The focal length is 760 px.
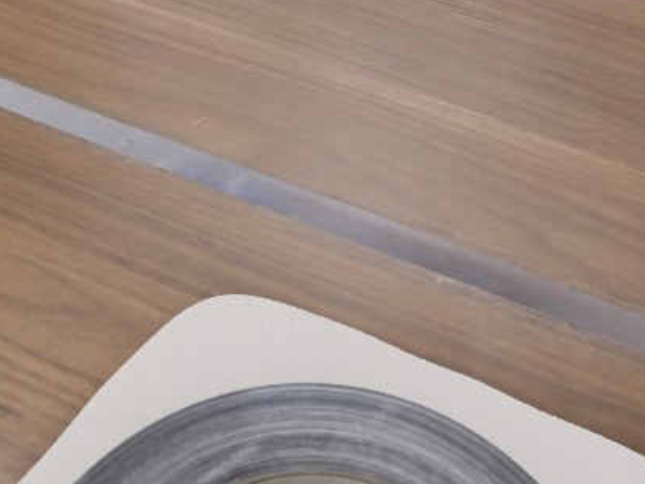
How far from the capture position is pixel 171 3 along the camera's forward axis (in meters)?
0.43

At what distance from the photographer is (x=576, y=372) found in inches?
10.78

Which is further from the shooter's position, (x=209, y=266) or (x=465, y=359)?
(x=209, y=266)

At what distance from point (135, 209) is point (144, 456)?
163 millimetres

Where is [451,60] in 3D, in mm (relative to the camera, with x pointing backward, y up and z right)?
(-406, 95, 68)

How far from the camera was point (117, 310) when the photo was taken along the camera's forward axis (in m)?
0.28

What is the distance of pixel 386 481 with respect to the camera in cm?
17.6

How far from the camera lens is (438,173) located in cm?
34.5

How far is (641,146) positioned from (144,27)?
26.2 cm

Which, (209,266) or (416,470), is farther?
(209,266)

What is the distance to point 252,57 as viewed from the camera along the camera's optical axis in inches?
15.75

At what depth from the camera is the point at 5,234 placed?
1.013 feet

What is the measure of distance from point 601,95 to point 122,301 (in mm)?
260

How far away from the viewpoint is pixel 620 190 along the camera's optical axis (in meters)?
0.34

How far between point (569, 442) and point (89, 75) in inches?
11.24

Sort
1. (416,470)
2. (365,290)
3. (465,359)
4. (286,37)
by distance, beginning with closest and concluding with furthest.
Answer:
(416,470)
(465,359)
(365,290)
(286,37)

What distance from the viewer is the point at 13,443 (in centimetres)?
24.6

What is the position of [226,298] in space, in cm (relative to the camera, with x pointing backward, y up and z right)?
(-25.7, -1.9, -3.3)

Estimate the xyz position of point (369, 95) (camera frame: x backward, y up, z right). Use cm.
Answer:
(-38.2, 7.2, 2.3)

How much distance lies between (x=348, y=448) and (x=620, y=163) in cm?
23.4

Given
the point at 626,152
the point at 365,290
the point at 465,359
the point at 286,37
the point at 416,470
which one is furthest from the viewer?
the point at 286,37

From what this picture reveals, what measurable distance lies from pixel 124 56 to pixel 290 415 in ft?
0.88
